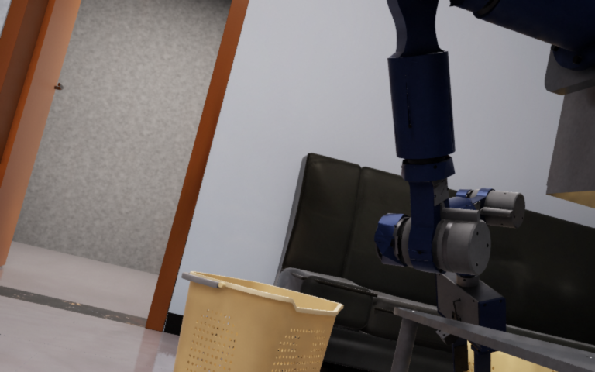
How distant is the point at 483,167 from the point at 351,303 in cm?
119.1

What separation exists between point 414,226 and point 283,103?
2076 millimetres

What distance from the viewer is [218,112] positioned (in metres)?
2.732

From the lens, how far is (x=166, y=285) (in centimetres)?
264.6

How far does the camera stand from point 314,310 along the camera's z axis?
1244 millimetres

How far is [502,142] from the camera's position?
9.702ft

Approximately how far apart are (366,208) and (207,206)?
645mm

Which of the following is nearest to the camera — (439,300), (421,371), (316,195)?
(439,300)

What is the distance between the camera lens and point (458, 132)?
292.4 centimetres

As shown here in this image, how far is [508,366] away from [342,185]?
157.4 centimetres

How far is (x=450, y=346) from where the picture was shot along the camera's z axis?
81.84 inches

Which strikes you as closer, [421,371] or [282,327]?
[282,327]

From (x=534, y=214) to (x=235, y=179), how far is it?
1247 millimetres

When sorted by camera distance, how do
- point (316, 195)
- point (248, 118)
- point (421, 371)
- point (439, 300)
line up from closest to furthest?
point (439, 300) → point (421, 371) → point (316, 195) → point (248, 118)

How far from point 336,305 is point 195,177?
1.417 m

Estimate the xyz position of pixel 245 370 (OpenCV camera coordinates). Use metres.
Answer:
(-0.089, 0.318, 1.149)

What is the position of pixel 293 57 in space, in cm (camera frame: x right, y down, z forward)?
(-1.8, -54.1, 281.8)

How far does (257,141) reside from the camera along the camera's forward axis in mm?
2766

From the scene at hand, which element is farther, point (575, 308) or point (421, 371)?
point (575, 308)

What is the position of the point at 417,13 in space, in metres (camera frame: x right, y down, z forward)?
(0.128, -0.183, 0.710)

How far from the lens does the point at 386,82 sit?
2883 mm

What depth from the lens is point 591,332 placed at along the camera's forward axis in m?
2.715

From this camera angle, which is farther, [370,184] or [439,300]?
[370,184]
